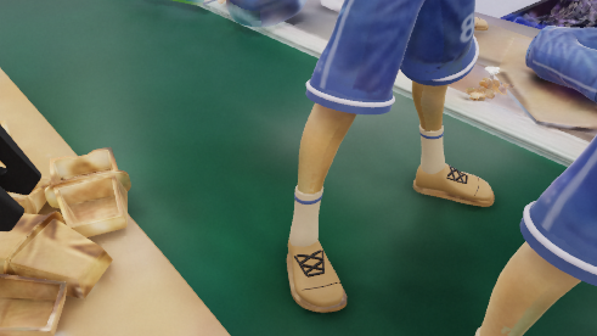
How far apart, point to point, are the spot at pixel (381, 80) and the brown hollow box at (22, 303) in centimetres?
30.4cm.
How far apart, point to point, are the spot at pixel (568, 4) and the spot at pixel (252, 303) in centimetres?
120.3cm.
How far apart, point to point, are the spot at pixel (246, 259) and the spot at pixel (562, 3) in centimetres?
116.8cm.
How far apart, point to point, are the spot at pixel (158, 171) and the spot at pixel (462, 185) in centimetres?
30.7cm.
